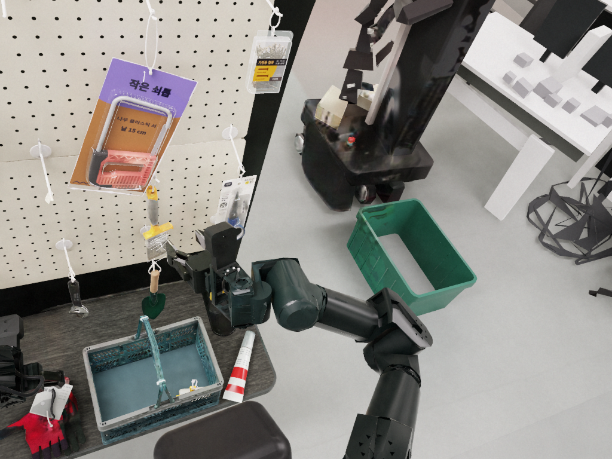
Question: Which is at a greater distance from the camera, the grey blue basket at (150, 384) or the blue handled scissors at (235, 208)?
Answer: grey blue basket

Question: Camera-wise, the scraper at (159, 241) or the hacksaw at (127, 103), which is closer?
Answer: hacksaw

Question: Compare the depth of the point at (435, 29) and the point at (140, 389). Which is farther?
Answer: point at (435, 29)

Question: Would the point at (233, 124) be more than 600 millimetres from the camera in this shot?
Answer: yep

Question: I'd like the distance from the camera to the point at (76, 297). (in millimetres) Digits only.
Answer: 1111

